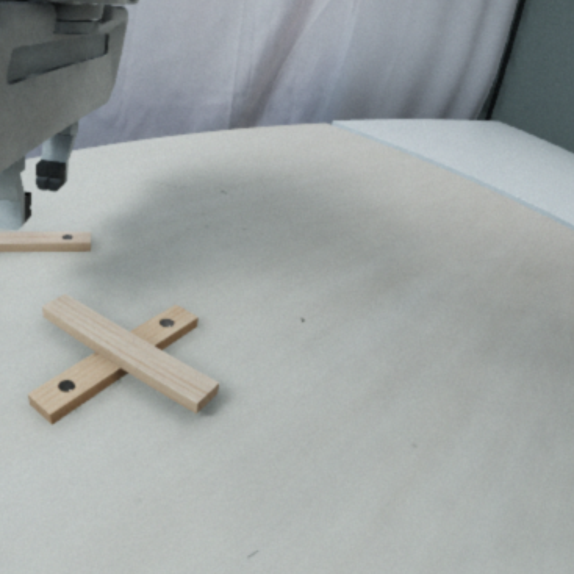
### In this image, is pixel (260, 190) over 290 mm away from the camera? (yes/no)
yes

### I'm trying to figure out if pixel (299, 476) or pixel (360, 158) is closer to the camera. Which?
pixel (299, 476)

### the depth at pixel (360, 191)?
551 mm

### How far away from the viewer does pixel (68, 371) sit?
212 mm

